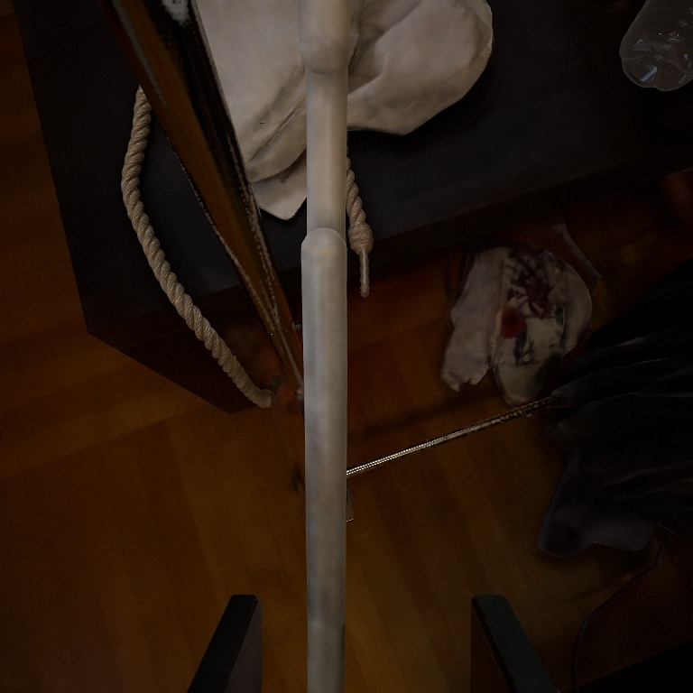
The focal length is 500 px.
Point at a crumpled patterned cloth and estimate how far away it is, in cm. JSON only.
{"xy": [506, 315], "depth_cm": 77.3}
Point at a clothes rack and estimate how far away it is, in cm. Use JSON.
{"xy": [207, 141], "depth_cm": 17.8}
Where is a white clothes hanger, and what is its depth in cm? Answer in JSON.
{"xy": [328, 154], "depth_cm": 8.2}
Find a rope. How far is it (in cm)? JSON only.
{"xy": [220, 346], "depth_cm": 34.6}
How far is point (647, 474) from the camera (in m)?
0.604
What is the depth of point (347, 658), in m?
0.696
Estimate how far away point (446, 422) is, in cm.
78.0
